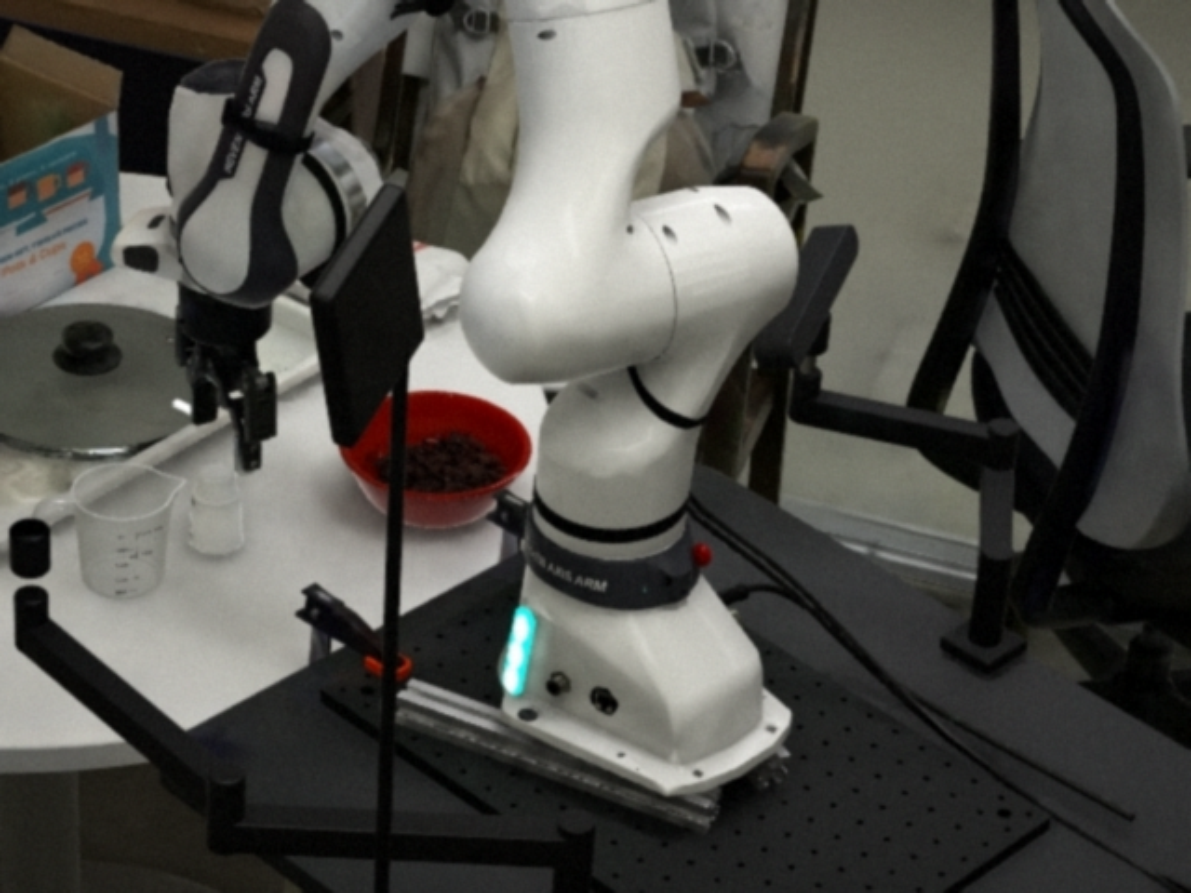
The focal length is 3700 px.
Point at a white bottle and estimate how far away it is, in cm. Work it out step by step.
Pixel: (216, 514)
Opposite edges: (215, 463), (215, 556)
Apparent size = 556 − 463 = 93 px
Actual size ≈ 7.8 cm
Distance from the camera = focal length × actual size / apparent size = 3700 × 7.8 / 93 = 310.3 cm
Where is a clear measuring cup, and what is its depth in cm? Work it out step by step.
Pixel: (138, 533)
Opposite edges: (33, 509), (167, 541)
Apparent size = √((167 − 33)² + (541 − 509)²) = 138 px
Actual size ≈ 11.1 cm
Distance from the camera = focal length × actual size / apparent size = 3700 × 11.1 / 138 = 297.6 cm
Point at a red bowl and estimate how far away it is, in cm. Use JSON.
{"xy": [440, 410], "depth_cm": 318.8}
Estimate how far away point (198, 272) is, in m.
2.761
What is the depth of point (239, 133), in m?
2.703
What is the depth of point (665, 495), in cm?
259.8
